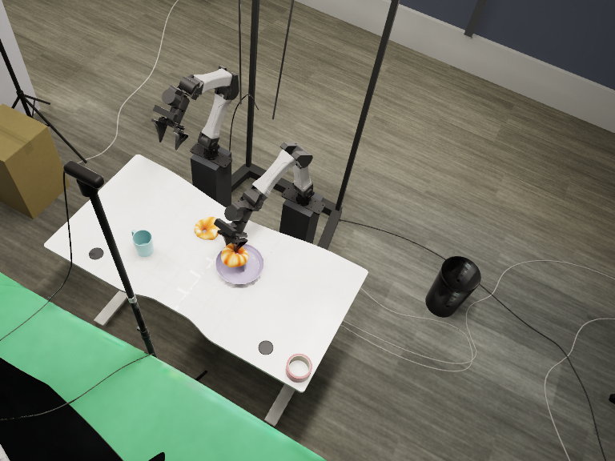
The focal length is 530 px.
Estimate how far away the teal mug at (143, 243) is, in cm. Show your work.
Real size ≈ 11.5 cm
Edges: (141, 229), (145, 257)
Apparent size = sqrt((145 - 141)^2 + (257 - 229)^2) = 28 px
Depth = focal length * real size / apparent size = 530 * 11.5 / 28 = 217.7 cm
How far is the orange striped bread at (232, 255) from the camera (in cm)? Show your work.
Real size ≈ 11.1 cm
Edges: (221, 255), (249, 255)
Apparent size = 249 - 221 = 28 px
Depth = focal length * real size / apparent size = 530 * 11.1 / 28 = 210.1 cm
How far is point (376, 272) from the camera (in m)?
3.105
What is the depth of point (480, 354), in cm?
289.0
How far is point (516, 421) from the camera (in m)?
2.703
